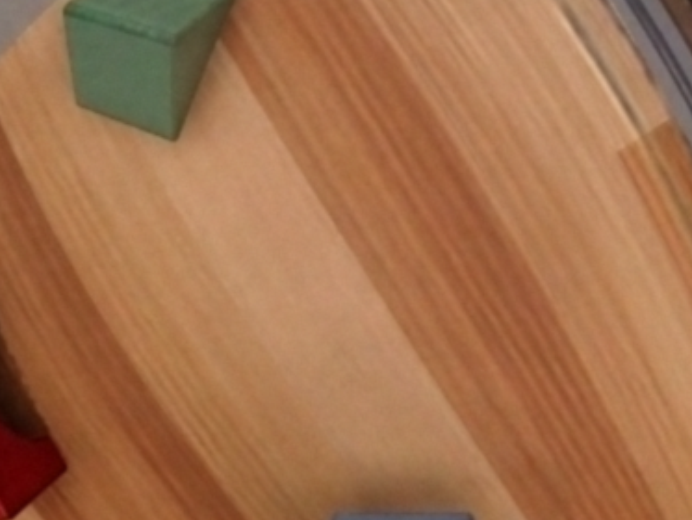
How far from the camera would you say the green roof block at pixel (114, 30) is? I need it in centimeters.
11
From this vantage point, how far off is pixel (179, 156)? I need it in centimeters.
13
What depth does the camera see pixel (611, 129) at? I need it in centimeters.
12
So how far away from us is pixel (221, 270) in this picture? I need it in centimeters.
13
Depth to pixel (249, 114), please. I need it in centimeters.
12
distance camera pixel (409, 409)
I need it in centimeters.
13
